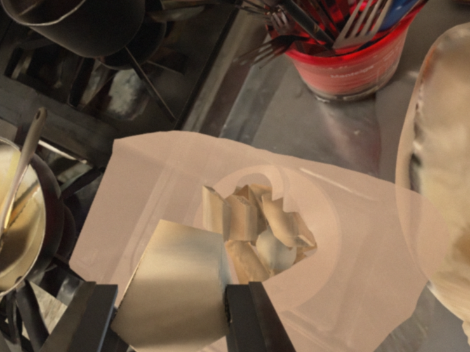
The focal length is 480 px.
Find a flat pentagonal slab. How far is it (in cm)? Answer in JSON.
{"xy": [186, 310], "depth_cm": 15.5}
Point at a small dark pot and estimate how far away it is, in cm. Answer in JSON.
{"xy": [86, 9], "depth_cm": 55.5}
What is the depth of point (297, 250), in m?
0.417
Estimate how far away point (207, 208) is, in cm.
38.6
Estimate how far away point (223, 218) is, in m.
0.375
